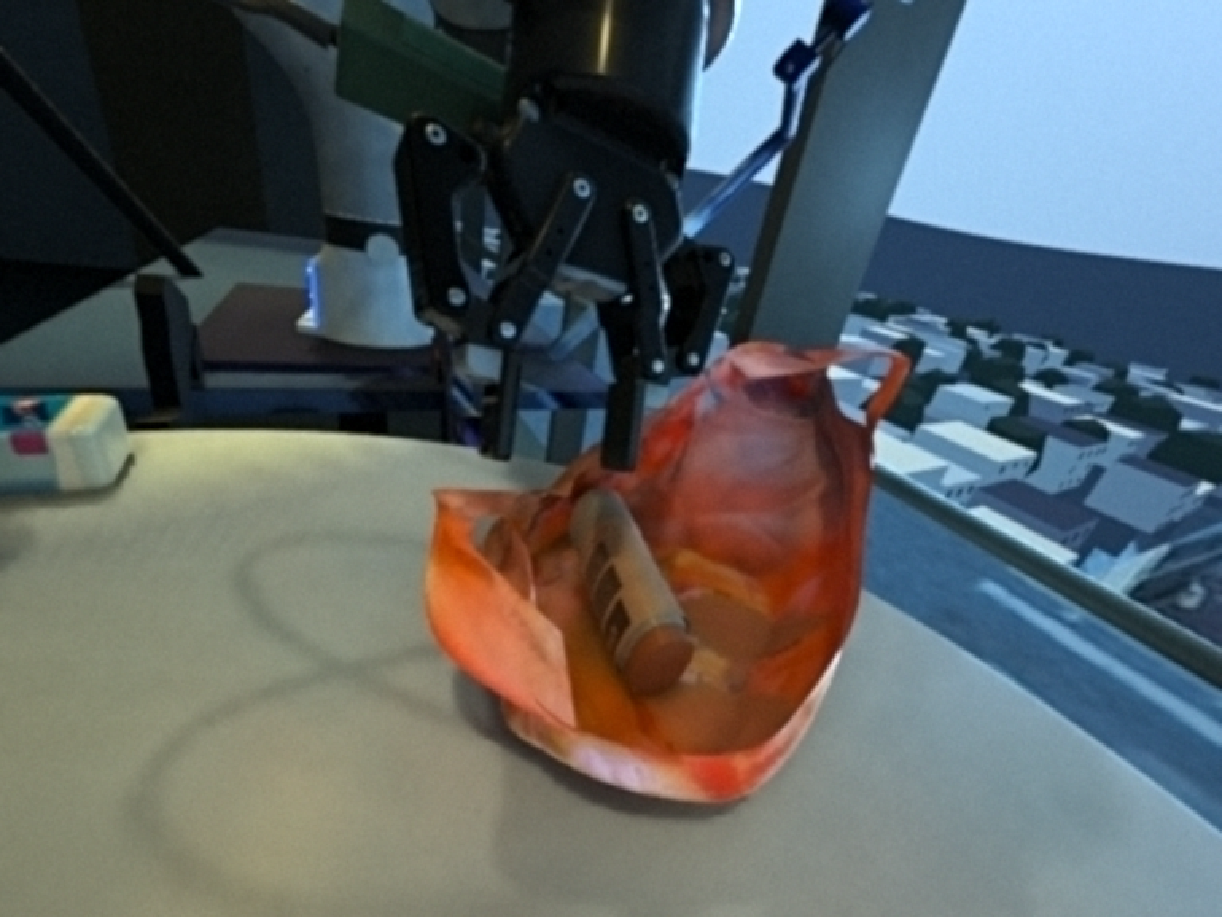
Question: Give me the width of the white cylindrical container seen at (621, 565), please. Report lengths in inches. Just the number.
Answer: 1.6

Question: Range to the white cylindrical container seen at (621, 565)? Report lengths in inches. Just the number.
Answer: 9.8

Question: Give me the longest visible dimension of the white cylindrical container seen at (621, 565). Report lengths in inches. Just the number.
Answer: 4.0

